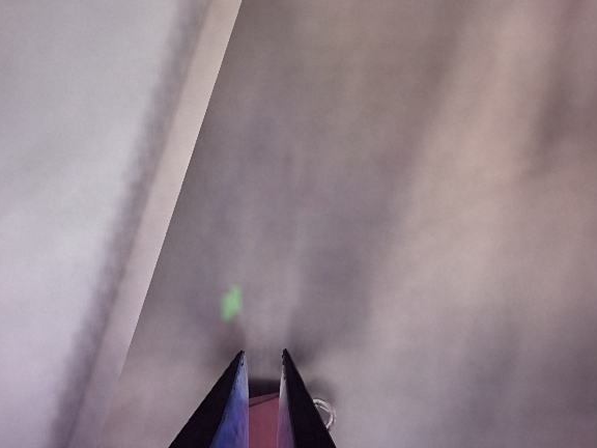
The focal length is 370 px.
Does the spot at pixel column 195, row 370 fall at a range of less than 5cm from the camera? Reply YES or NO. Answer: NO.
How far is the spot at pixel column 391, row 99 from where the picture was taken? Reply in plain English. Answer: Roughly 10.3cm from the viewpoint.
Estimate, in the real 3D scene, the distance from the spot at pixel column 229, row 211 to the spot at pixel column 300, row 175. Reply in plain English. Answer: They're about 2.2cm apart.
Distance of the spot at pixel column 537, row 151 from the lens? Reply in plain English. Answer: The spot at pixel column 537, row 151 sits about 10.4cm away.
What's the z-distance of the spot at pixel column 337, row 298 from the camera? Reply in plain English. Answer: About 10.6cm from the camera.
Find the depth of the spot at pixel column 300, row 175. Reply in plain English. Answer: 10.4cm from the camera.
Not the pixel distance, the real one: how far is the spot at pixel column 337, row 144 from the spot at pixel column 337, row 298? Reply in plain English. Answer: About 4.4cm, straight-line.
